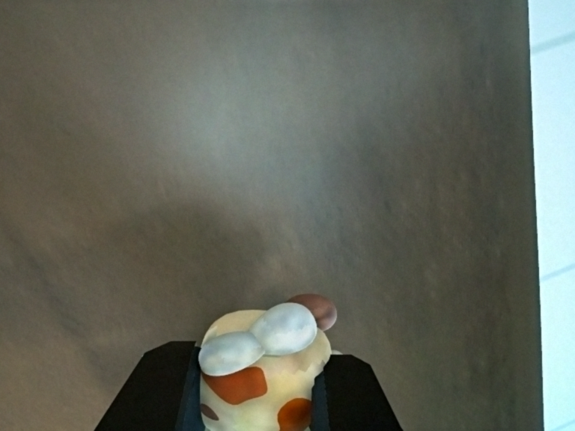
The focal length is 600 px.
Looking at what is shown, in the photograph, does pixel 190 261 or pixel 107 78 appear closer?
pixel 107 78

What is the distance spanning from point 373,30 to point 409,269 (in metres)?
0.081

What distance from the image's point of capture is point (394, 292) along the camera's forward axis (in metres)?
0.204

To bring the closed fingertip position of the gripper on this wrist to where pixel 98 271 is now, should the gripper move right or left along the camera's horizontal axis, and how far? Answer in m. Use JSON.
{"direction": "left", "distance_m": 0.045}

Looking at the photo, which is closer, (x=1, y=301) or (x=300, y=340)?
(x=300, y=340)

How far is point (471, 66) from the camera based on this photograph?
17.6cm

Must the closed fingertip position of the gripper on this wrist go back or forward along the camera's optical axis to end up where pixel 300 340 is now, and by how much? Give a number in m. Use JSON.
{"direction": "back", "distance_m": 0.021}

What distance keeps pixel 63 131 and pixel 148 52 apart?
29mm

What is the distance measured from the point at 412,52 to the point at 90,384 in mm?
136

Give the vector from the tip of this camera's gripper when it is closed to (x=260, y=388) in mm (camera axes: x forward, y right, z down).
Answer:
(-20, 2, -3)

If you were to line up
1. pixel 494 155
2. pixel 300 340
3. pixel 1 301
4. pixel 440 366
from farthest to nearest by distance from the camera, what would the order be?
pixel 440 366, pixel 494 155, pixel 1 301, pixel 300 340

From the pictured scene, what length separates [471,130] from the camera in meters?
0.185

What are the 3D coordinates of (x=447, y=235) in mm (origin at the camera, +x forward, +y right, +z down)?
(201, 53, 7)

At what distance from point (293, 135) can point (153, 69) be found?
4.2cm

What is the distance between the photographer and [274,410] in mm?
136

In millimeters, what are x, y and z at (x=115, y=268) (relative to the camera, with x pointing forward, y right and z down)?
(169, -48, 15)

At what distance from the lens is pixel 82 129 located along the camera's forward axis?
0.150 metres

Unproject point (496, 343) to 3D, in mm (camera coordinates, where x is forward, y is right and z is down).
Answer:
(231, 80, 49)

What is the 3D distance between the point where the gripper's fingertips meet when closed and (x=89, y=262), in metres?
0.056

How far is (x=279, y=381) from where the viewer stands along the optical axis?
136 mm

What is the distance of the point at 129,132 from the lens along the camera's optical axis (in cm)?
15.4

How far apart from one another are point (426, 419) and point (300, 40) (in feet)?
0.519

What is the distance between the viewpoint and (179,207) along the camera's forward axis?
16.7 centimetres

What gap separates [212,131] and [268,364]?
63 mm

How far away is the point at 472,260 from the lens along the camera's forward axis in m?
0.209

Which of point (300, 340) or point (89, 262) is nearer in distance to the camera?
point (300, 340)

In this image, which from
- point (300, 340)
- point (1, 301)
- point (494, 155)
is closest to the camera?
point (300, 340)
